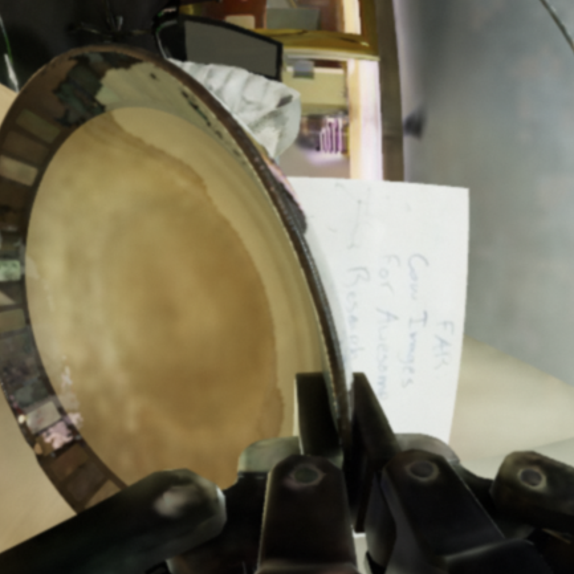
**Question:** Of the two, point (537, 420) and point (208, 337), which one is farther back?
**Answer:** point (537, 420)

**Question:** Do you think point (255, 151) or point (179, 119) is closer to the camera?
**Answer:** It looks like point (255, 151) is nearer.

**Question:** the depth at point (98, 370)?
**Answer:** Estimated at 19cm.

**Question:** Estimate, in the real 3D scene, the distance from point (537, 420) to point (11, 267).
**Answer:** My estimate is 176cm.

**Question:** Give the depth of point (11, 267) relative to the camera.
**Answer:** 17cm, roughly.

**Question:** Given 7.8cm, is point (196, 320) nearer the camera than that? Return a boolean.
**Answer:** False

